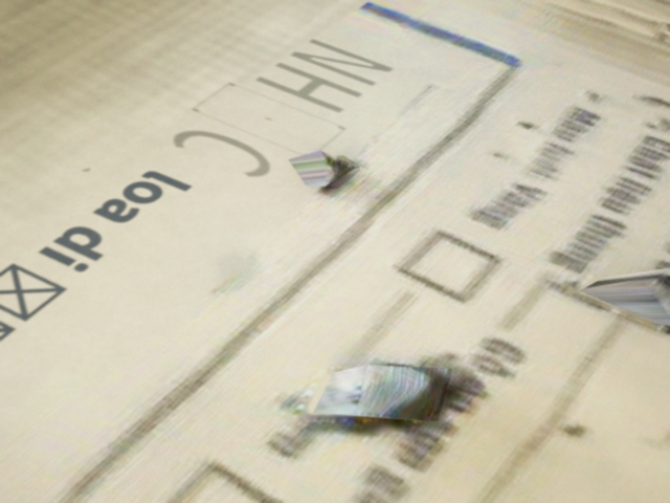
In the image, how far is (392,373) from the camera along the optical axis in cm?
26.4

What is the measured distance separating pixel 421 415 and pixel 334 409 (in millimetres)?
23

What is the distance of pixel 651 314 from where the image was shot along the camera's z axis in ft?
0.931

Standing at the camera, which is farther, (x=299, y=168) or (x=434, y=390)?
(x=299, y=168)

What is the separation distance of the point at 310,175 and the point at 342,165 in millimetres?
12

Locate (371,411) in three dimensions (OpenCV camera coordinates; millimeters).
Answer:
(9, 42, 252)

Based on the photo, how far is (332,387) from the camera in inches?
10.42

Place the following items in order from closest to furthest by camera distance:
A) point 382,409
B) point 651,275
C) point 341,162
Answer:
point 382,409 < point 651,275 < point 341,162

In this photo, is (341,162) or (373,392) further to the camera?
(341,162)

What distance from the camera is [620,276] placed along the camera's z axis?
0.294 meters

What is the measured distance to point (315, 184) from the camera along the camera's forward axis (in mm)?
326

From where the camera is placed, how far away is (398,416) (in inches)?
10.01

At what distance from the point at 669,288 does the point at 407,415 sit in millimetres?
89

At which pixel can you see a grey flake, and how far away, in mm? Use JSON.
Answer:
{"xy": [386, 395], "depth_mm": 256}

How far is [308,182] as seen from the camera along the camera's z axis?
328mm

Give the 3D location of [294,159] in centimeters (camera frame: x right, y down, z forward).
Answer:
(-1.4, -3.2, 33.6)

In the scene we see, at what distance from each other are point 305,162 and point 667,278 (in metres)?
0.125

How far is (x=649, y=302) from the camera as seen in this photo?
282mm
